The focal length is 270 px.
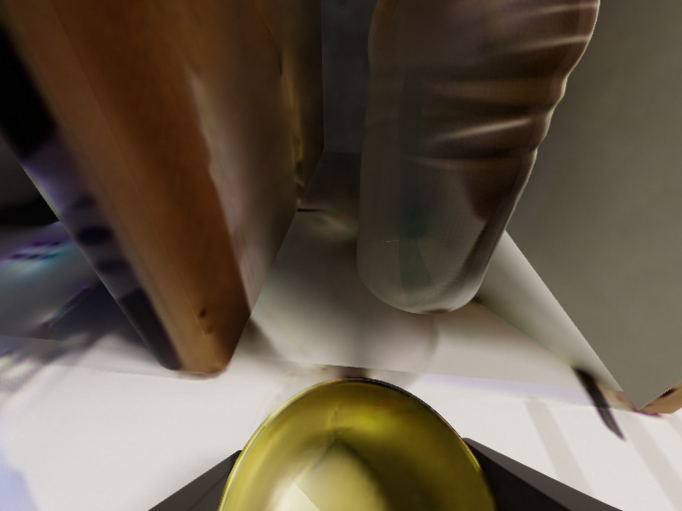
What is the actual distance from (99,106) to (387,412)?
0.346ft

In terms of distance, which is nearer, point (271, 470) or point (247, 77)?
point (271, 470)

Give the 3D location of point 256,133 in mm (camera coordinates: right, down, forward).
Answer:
(-47, -68, 149)

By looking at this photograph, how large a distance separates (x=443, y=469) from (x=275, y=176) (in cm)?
17.5

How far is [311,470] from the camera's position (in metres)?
0.083

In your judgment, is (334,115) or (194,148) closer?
(194,148)

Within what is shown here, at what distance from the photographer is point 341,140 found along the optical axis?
41.2 cm

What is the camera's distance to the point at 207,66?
3.90 inches

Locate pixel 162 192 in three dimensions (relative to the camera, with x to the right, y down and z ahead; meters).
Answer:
(-0.054, -0.019, 0.081)

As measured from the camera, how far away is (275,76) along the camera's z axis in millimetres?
174

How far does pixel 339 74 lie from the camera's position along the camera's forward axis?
0.359 metres

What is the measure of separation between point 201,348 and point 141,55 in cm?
10.5

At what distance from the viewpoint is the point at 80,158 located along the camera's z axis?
2.67 inches

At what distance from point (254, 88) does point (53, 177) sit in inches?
4.05

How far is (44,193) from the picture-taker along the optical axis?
0.076m

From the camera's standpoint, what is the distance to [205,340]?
11.8 cm

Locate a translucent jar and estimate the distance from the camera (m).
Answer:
(480, 35), 0.084 m

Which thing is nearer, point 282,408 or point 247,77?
point 282,408
